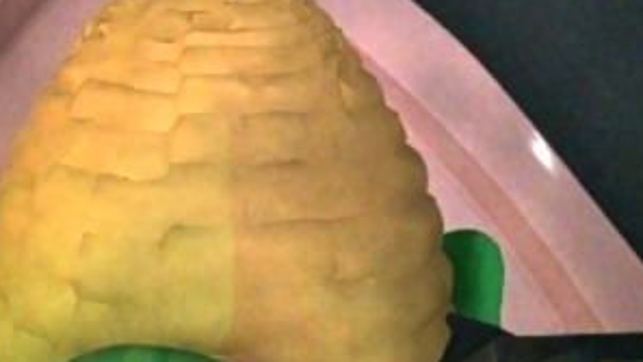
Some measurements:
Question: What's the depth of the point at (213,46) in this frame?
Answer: 70 mm

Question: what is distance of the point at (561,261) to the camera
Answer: 217 mm

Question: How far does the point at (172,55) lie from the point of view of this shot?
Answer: 69 mm

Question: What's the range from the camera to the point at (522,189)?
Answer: 213 mm

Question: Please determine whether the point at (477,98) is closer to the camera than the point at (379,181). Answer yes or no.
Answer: no

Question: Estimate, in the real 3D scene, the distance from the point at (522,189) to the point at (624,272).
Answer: 27 mm

